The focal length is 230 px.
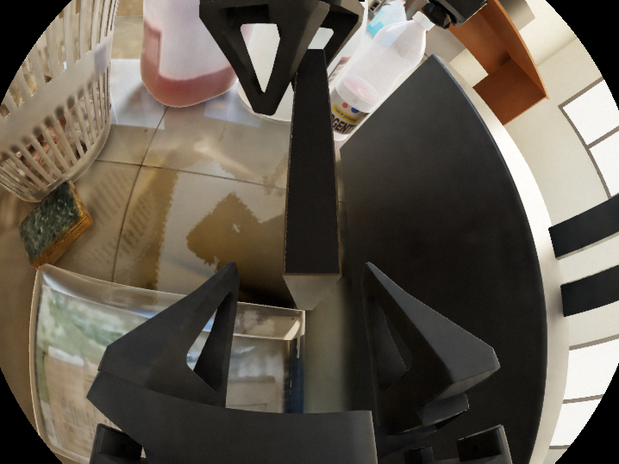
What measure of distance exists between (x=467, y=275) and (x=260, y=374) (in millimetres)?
208

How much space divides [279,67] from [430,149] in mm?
159

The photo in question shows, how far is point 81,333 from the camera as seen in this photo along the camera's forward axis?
125 millimetres

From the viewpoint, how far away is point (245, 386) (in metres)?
0.184

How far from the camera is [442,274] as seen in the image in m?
0.165

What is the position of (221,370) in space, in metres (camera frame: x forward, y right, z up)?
(0.084, -0.038, -0.061)

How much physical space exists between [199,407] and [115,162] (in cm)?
33.3

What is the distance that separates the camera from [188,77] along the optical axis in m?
0.241

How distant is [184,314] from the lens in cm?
6.2

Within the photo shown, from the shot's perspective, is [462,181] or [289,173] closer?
[289,173]

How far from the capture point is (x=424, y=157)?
0.196m

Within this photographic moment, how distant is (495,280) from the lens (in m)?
0.122

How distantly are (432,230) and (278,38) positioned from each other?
0.302 m

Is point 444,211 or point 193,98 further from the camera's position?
point 193,98

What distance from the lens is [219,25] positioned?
79 millimetres

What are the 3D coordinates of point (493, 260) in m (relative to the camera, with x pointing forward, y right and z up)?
(0.126, 0.129, -0.019)
